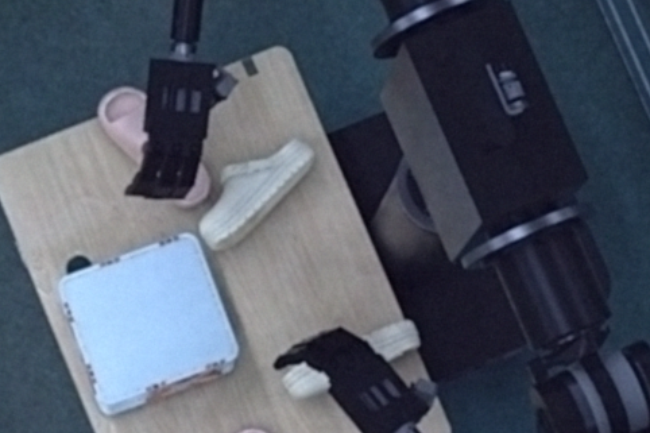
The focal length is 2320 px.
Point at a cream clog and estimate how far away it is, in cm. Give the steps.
Location: (223, 229)
Edge pixels: (201, 234), (297, 138)
Size in pixels = √((297 - 201)² + (234 - 138)²) = 136 px
Real size ≈ 25.2 cm
Distance from the camera = focal length · real size / size in pixels = 2320 · 25.2 / 136 = 429.9 cm
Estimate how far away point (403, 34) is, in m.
3.492
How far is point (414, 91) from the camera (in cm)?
347.3
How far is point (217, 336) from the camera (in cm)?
406.2
